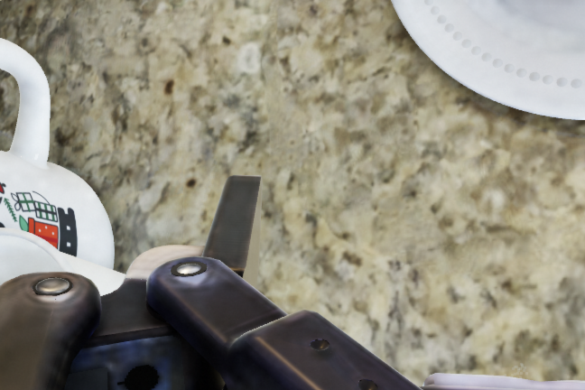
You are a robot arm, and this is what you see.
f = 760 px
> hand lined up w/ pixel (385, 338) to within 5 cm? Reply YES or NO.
NO.
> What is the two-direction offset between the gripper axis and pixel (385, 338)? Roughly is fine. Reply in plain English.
To line the gripper up with pixel (385, 338) in its own frame, it should move 1 cm to the left and 10 cm down.
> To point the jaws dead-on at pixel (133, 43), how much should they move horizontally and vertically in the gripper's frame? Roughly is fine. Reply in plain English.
Move the gripper 13 cm to the left and 2 cm down.
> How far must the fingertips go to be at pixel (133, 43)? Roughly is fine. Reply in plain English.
26 cm from the fingertips.
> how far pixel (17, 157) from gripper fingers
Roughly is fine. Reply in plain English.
24 cm from the fingertips.
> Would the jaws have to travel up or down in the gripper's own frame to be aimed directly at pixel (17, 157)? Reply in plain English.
Move down.
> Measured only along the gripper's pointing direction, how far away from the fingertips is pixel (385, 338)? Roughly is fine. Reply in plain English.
Estimated 8 cm.
